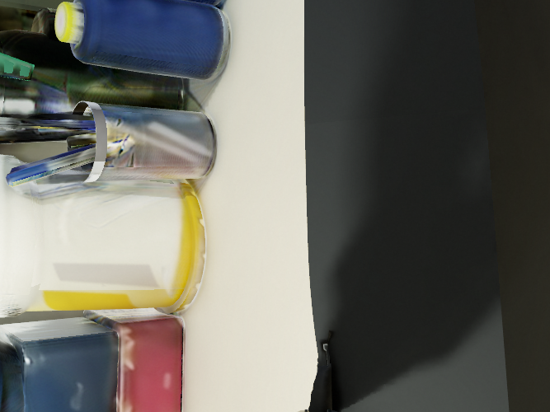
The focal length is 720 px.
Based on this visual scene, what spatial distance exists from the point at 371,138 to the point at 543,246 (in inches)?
2.99

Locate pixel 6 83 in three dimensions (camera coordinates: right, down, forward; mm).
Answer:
(-183, -84, 490)

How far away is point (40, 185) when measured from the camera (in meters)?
0.486

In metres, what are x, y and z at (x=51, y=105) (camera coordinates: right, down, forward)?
(-0.158, -0.071, 0.508)

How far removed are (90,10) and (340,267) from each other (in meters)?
0.295

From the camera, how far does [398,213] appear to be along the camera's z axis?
0.773ft

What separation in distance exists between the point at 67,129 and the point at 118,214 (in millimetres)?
71

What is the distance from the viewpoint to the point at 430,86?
23.6 centimetres

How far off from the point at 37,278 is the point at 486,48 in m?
0.343

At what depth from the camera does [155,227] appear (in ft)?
1.706

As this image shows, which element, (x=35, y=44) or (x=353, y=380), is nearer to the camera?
(x=353, y=380)

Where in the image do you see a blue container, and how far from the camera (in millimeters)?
(86, 344), 523 millimeters

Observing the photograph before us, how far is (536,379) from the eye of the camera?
24.3 cm

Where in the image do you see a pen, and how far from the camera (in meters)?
(76, 161), 0.478 meters

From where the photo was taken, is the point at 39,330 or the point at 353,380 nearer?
the point at 353,380

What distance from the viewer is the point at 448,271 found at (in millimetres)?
234

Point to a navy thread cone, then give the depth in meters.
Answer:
(100, 35), 0.455 meters

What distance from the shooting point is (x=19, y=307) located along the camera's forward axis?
48.5cm

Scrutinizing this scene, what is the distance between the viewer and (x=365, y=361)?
0.237 meters
